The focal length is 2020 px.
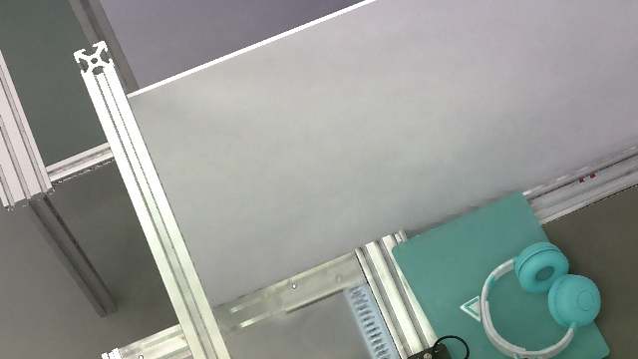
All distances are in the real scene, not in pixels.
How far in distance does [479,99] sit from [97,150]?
795 millimetres

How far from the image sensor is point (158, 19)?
3.01 m

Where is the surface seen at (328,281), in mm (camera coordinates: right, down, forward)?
(16, 170, 3353)

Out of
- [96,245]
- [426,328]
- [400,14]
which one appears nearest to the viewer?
[400,14]

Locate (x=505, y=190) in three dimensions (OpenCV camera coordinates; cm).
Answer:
(31.5, 1.9, 339.8)

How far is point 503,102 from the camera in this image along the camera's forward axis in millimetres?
3011

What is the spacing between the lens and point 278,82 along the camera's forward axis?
2631 mm

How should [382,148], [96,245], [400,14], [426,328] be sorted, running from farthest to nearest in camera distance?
[96,245] → [426,328] → [382,148] → [400,14]

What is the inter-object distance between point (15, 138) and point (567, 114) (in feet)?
3.17

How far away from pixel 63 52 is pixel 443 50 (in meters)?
1.00

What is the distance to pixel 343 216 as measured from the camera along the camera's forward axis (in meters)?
3.21

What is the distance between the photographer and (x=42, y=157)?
3465 mm

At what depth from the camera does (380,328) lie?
3310 millimetres

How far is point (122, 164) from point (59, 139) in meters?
1.12

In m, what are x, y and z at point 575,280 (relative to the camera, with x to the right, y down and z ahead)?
(0.410, 0.162, 3.222)

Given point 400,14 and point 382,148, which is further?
point 382,148

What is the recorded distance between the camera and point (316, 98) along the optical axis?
8.947ft

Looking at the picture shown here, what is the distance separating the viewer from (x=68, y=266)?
3814mm

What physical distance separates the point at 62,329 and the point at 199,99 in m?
1.67

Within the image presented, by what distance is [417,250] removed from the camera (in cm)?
334.8

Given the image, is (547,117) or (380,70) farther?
(547,117)

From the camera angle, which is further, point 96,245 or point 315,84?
point 96,245

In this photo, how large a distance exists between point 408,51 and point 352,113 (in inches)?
6.46
